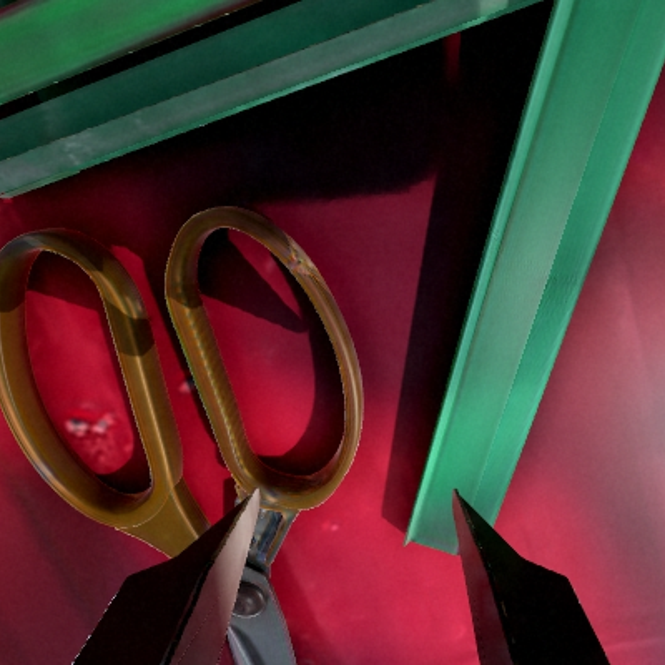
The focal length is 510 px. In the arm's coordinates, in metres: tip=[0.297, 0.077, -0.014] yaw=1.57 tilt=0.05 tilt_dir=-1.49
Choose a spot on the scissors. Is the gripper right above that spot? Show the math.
Scissors: at (173, 519)
Where the gripper would land: (367, 407)
Error right in the image ≈ -0.060 m
Error up in the image ≈ -0.034 m
Image right, in the arm's axes = (cos(yaw), sin(yaw)) = (cos(1.57), sin(1.57)) = (0.001, 1.000)
Image up, in the arm's axes = (-sin(yaw), cos(yaw)) = (-1.000, 0.001)
Move = error right * image right + error up * image up = -0.060 * (0.001, 1.000) + (-0.034) * (-1.000, 0.001) = (0.034, -0.060) m
Goal = tip + move = (0.297, 0.077) + (0.034, -0.060) = (0.331, 0.017) m
Distance to move = sqrt(0.034^2 + (-0.060)^2) = 0.069 m
Lined up (within 0.02 m)? 0.069 >= 0.02, so no
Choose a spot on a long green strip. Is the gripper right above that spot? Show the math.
Long green strip: at (556, 182)
Where the gripper would land: (367, 407)
Error right in the image ≈ 0.047 m
Error up in the image ≈ 0.066 m
Image right, in the arm's axes = (cos(yaw), sin(yaw)) = (cos(1.57), sin(1.57)) = (0.001, 1.000)
Image up, in the arm's axes = (-sin(yaw), cos(yaw)) = (-1.000, 0.001)
Move = error right * image right + error up * image up = 0.047 * (0.001, 1.000) + 0.066 * (-1.000, 0.001) = (-0.066, 0.047) m
Goal = tip + move = (0.297, 0.077) + (-0.066, 0.047) = (0.231, 0.124) m
Distance to move = sqrt((-0.066)^2 + 0.047^2) = 0.081 m
Lined up (within 0.02 m)? 0.081 >= 0.02, so no
